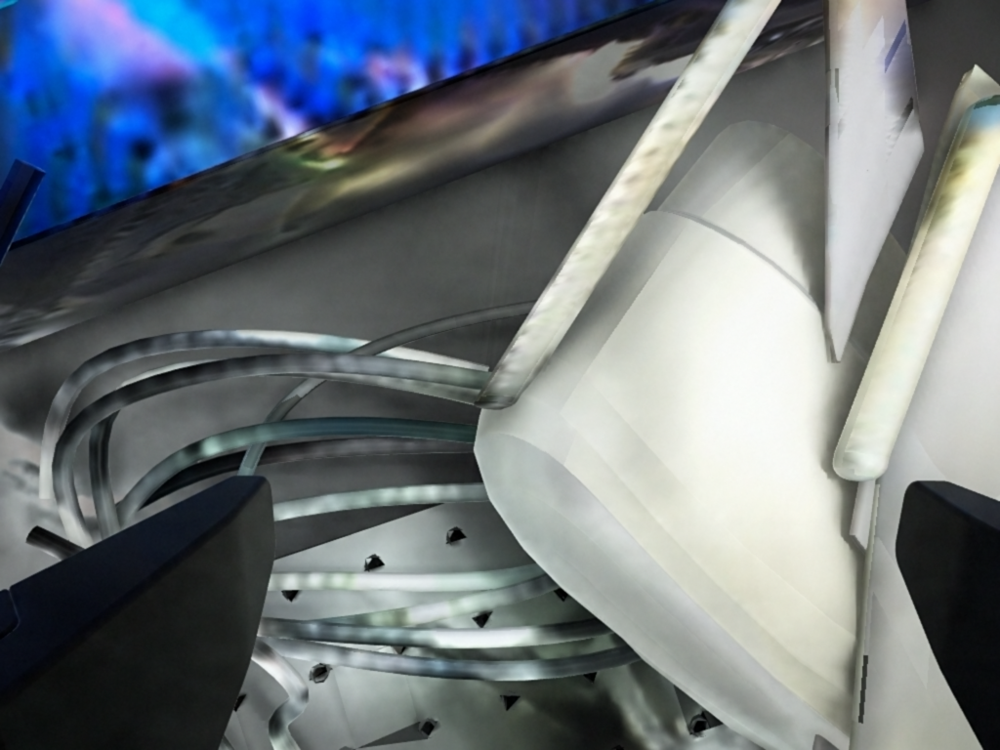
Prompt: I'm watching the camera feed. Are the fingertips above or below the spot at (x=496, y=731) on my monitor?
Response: above

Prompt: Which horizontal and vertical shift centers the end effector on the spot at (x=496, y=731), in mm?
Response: 11 left, 141 down

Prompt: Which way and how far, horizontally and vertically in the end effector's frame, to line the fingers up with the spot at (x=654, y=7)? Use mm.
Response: 24 right, 58 up

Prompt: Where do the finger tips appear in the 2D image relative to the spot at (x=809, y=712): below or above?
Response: above

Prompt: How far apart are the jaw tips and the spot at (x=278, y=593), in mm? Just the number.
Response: 188

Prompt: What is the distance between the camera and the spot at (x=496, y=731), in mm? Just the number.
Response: 275

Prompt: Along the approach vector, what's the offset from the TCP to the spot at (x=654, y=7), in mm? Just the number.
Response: 120

